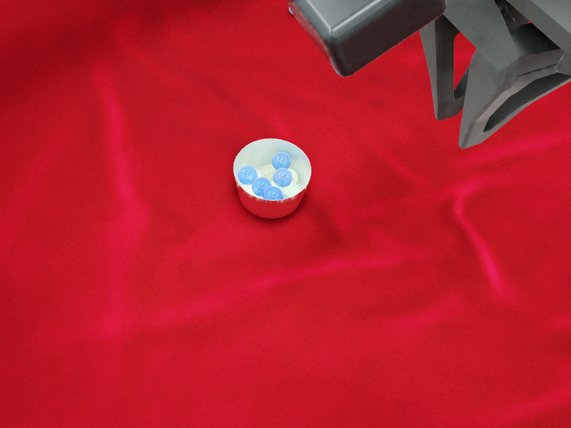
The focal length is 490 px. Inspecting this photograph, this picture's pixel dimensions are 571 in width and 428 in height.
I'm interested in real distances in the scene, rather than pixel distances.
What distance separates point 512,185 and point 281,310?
206mm

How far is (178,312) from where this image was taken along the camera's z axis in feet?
1.00

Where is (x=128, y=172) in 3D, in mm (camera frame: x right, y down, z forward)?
(-114, -30, 357)

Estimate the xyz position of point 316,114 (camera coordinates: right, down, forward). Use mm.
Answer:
(25, -82, 403)

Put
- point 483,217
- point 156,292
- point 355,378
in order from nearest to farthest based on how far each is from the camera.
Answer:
point 355,378, point 156,292, point 483,217

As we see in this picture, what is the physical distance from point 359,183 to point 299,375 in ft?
0.49

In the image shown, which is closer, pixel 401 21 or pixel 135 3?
pixel 401 21

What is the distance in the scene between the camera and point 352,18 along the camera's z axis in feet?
0.48

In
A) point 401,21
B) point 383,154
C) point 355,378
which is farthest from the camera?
point 383,154

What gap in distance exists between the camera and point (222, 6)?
46.9 centimetres

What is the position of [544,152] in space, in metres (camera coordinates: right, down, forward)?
(0.210, -0.050, 0.397)

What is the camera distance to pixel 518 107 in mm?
241

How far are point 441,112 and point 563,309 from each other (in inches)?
6.41

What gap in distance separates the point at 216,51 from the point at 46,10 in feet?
0.54

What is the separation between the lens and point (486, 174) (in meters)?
0.38

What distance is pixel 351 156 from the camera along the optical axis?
381 mm

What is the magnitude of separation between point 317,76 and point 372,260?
0.597 feet

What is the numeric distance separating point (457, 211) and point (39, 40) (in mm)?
377

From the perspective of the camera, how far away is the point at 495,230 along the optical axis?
13.93 inches

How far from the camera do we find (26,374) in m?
0.28

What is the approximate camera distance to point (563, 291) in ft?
1.08

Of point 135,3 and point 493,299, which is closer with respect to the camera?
point 493,299

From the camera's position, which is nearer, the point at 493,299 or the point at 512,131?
the point at 493,299
